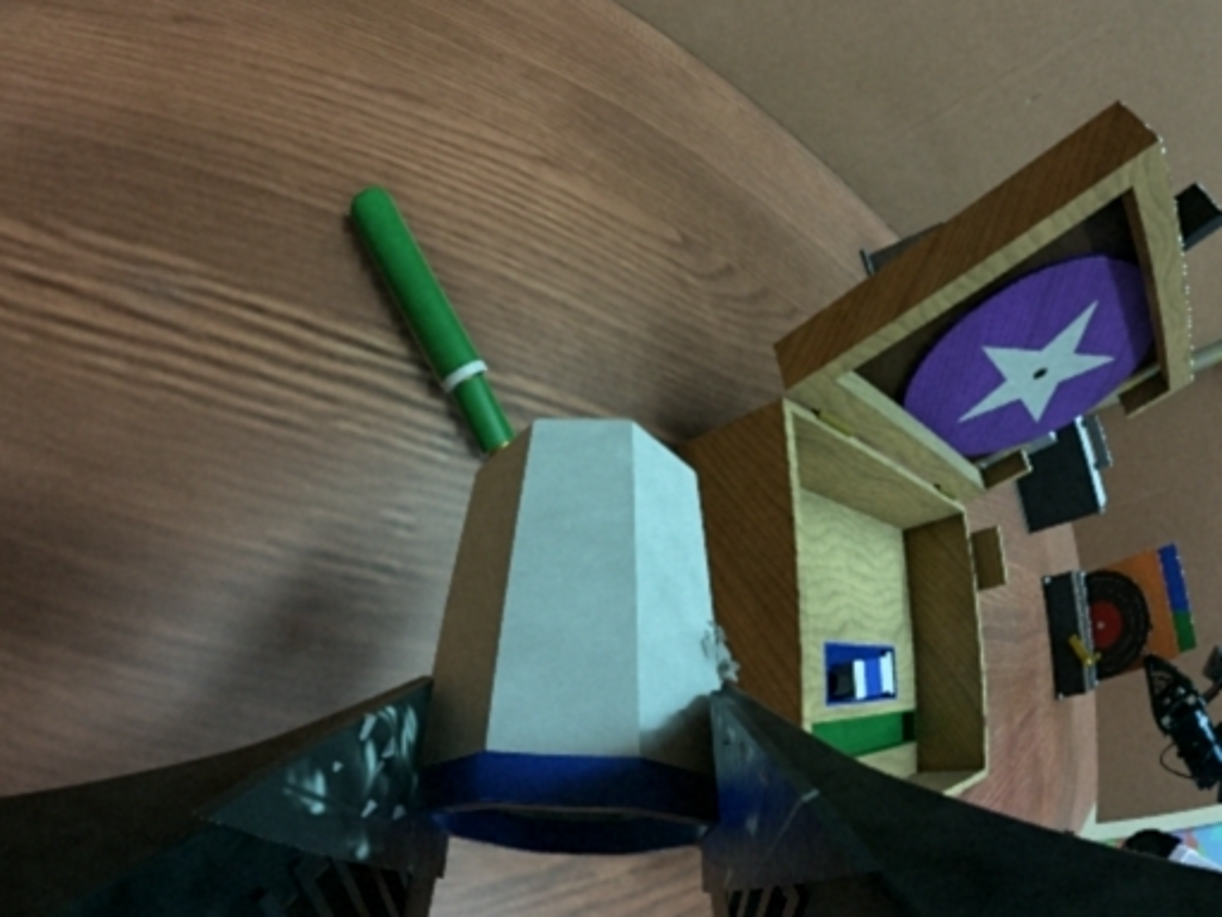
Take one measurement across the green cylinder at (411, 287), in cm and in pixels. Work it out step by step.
True span ≈ 1.4 cm
Opposite edges: (393, 298), (434, 275)
Apparent span = √((434 - 393)² + (298 - 275)²) = 47 px
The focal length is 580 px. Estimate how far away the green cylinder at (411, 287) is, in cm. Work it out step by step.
Distance = focal length · true span / apparent span = 580 · 1.4 / 47 = 17.3 cm
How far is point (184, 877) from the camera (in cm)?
1.9
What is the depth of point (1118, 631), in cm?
49.7
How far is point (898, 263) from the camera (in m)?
0.164
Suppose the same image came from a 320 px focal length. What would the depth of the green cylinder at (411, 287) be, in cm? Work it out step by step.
Distance = focal length · true span / apparent span = 320 · 1.4 / 47 = 9.5 cm
